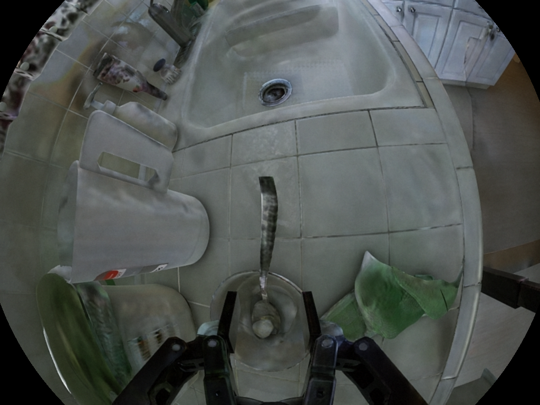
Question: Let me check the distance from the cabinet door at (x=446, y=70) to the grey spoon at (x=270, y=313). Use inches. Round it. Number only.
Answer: 65

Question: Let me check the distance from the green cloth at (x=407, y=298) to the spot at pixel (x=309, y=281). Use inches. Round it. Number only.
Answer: 5

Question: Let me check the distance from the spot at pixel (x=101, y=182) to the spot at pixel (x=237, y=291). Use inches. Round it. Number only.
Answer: 7

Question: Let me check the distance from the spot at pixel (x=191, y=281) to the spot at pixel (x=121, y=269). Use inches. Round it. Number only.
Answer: 6

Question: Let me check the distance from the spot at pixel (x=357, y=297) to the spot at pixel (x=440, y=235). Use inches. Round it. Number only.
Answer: 5

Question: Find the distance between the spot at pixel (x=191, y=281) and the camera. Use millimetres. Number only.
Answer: 299

